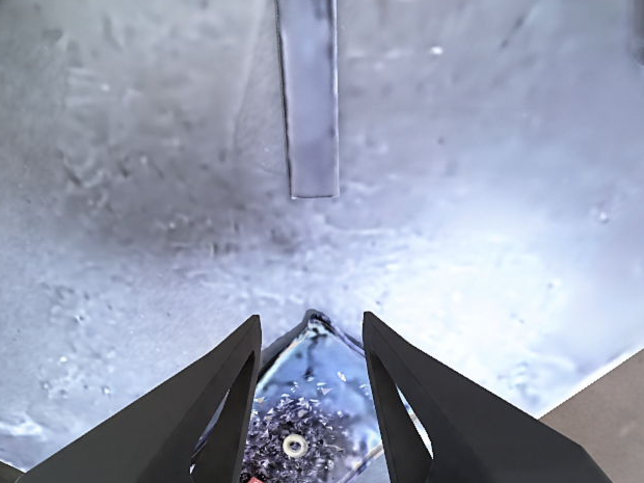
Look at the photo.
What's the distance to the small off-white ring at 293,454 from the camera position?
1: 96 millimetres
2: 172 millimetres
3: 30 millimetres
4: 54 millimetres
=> 2: 172 millimetres
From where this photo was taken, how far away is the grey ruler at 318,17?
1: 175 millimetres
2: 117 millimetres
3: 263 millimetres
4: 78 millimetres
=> 2: 117 millimetres
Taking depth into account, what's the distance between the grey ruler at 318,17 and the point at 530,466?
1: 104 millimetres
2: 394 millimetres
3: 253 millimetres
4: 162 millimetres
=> 4: 162 millimetres
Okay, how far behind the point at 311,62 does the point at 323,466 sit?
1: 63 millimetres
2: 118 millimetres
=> 1: 63 millimetres
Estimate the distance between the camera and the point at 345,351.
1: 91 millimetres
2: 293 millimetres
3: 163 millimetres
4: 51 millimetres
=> 3: 163 millimetres
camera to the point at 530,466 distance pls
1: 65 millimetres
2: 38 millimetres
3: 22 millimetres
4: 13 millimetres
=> 2: 38 millimetres
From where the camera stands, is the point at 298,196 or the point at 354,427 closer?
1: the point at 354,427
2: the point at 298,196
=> 2: the point at 298,196
